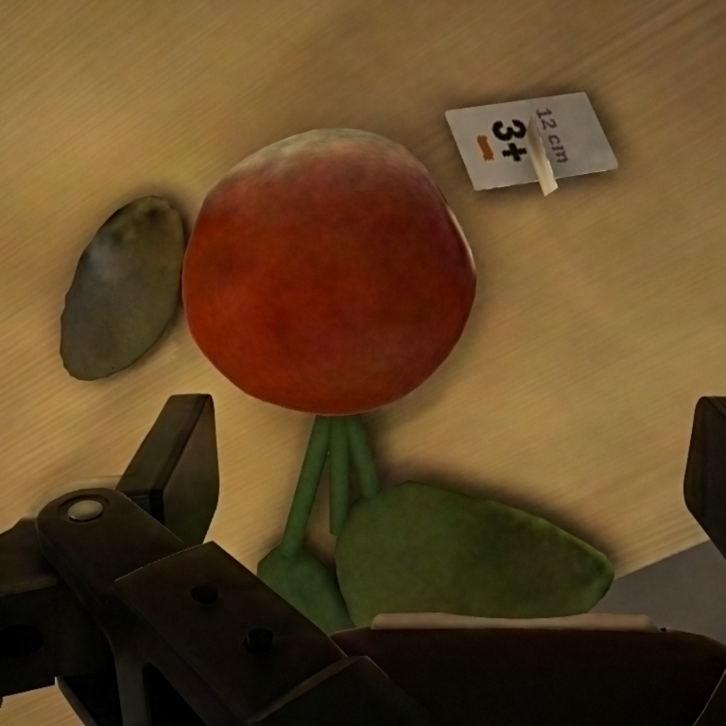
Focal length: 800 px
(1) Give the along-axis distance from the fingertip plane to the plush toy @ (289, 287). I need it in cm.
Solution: about 4.5 centimetres
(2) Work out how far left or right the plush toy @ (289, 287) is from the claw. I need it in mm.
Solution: left by 34 millimetres
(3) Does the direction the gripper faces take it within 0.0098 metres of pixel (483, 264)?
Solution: no
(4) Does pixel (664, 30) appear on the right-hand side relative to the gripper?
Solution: yes
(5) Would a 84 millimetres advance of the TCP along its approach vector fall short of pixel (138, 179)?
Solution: yes
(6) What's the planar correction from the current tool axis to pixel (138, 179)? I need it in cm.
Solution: left by 9.5 centimetres; up by 2.6 centimetres
